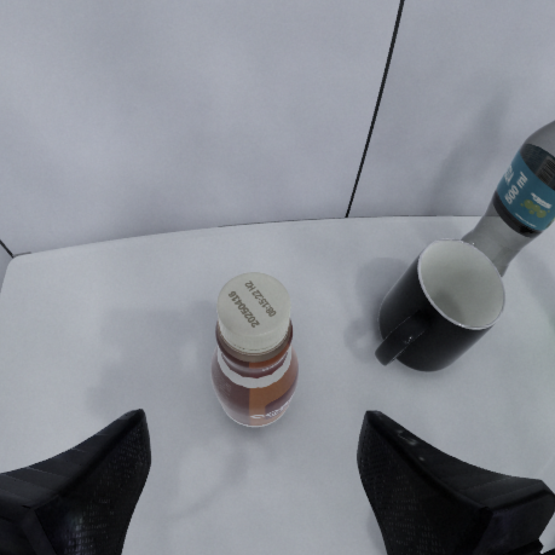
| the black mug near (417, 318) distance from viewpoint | 245 mm. |
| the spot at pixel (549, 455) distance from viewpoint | 256 mm. |
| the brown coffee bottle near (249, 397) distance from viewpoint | 192 mm. |
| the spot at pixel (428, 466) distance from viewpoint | 72 mm. |
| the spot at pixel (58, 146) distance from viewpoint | 251 mm. |
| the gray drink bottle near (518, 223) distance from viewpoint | 258 mm. |
